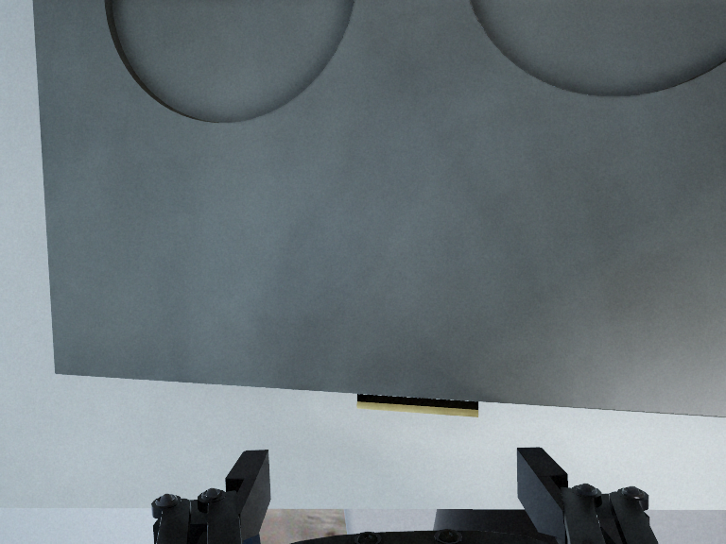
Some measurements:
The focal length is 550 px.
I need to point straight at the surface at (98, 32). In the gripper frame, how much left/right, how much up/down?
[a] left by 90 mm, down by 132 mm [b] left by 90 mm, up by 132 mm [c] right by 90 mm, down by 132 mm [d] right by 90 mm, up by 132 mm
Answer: b
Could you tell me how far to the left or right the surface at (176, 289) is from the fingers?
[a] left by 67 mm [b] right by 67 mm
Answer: a
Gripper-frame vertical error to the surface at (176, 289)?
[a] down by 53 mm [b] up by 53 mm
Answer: b
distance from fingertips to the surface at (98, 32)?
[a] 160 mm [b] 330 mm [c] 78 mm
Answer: a
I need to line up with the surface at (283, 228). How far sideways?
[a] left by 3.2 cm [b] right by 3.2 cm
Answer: a
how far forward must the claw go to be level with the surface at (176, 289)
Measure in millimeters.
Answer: 15 mm
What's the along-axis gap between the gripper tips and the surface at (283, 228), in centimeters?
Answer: 0.6 cm
